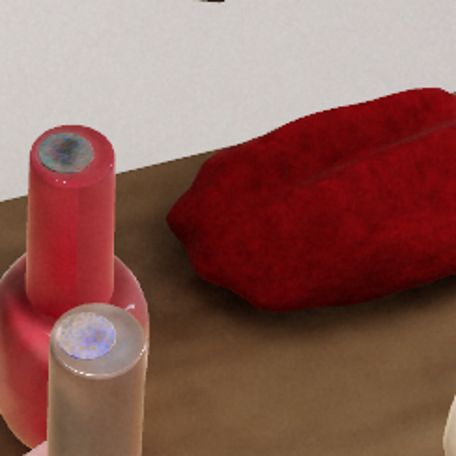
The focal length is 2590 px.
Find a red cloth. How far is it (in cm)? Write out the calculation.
Location: (369, 219)
Endpoints: (336, 108), (394, 293)
Size in the image = sqrt((394 - 336)^2 + (293 - 108)^2) = 194 px
Real size: about 3.7 cm
Depth = focal length * real size / size in the image = 2590 * 3.7 / 194 = 49.4 cm
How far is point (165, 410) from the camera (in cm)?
48.0
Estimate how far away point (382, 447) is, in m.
0.47
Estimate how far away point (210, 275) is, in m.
0.49
